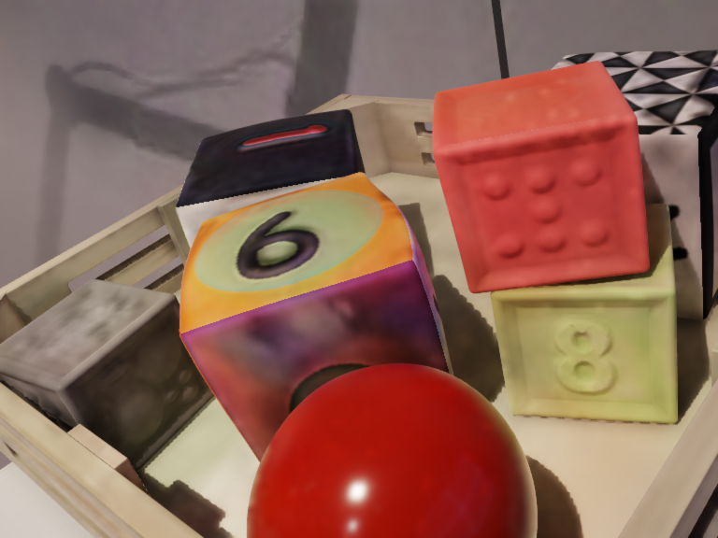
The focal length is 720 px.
Q1. How far from the camera would you say the point at <306, 143> is? Use cm. Number only.
A1. 31.1

Q2. The point at <552, 246> and the point at <308, 184>: which one is nearer to the camera?
A2. point at <552, 246>

Q3. What's the depth to the point at <49, 291>? Use cm. Number only.
A3. 34.2

Q4. The point at <602, 148> closer than 44 centimeters to the lens?
A4. Yep.

